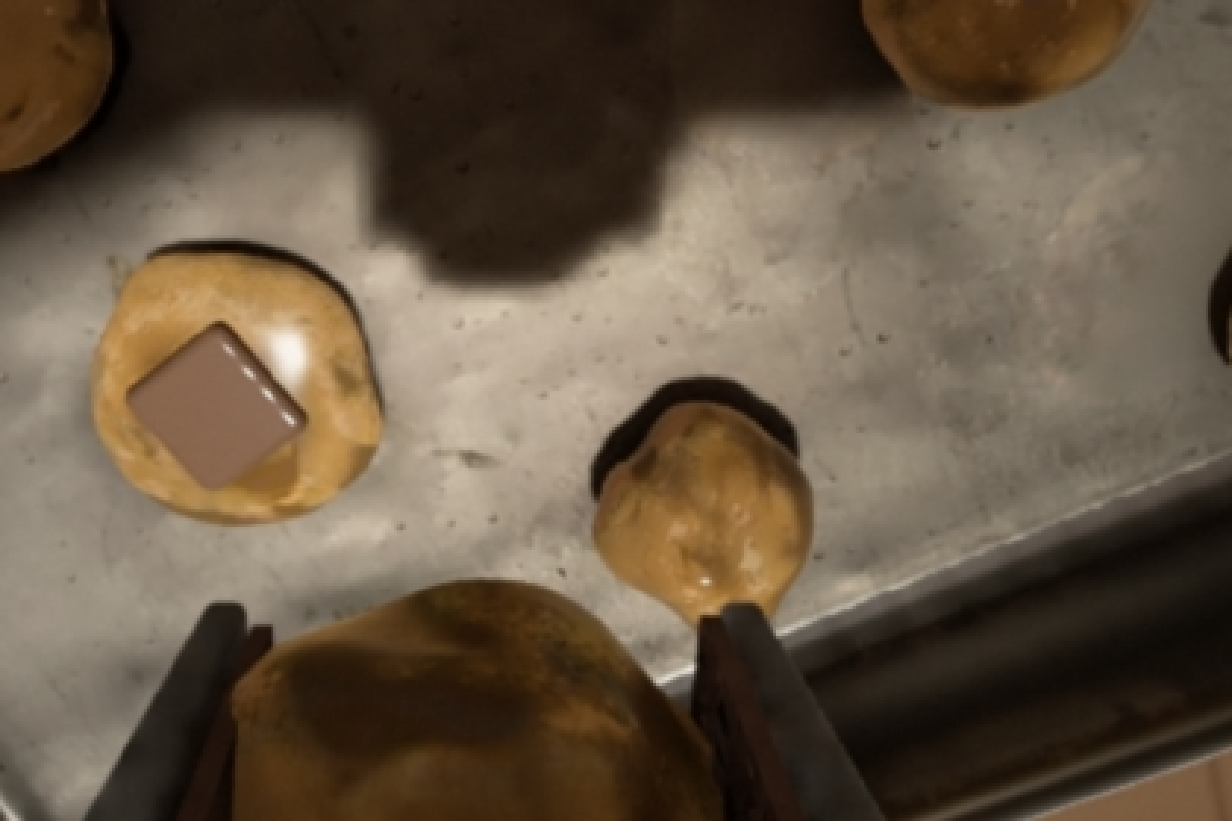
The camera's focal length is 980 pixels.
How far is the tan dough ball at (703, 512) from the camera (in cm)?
18.3
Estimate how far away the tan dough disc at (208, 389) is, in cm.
20.0
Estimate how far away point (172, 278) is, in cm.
19.3
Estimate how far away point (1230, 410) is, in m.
0.21
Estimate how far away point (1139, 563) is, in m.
0.22
